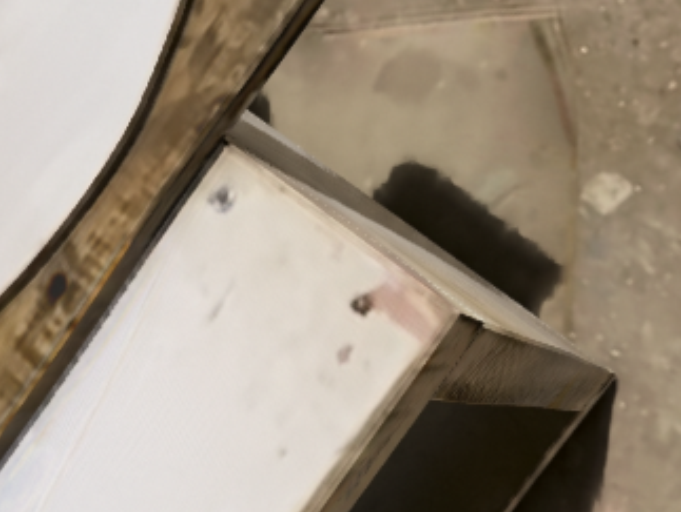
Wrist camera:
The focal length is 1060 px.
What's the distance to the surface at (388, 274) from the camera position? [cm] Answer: 26.0 cm
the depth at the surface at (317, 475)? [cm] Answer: 26.1 cm
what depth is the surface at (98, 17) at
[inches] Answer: 11.0 in
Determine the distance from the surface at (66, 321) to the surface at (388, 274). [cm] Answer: 8.9 cm
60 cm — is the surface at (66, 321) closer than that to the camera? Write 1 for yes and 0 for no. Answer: 1
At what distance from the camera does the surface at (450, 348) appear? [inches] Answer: 10.4 in
